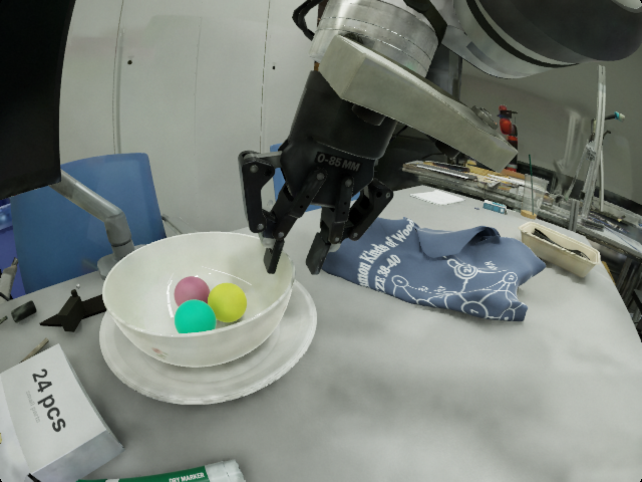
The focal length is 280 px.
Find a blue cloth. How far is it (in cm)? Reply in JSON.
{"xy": [467, 269], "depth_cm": 34.7}
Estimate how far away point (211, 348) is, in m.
0.16
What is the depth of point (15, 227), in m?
0.40
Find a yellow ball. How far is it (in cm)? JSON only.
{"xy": [234, 306], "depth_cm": 24.0}
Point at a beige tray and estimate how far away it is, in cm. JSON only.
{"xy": [582, 270], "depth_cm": 39.6}
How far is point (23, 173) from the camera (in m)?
0.14
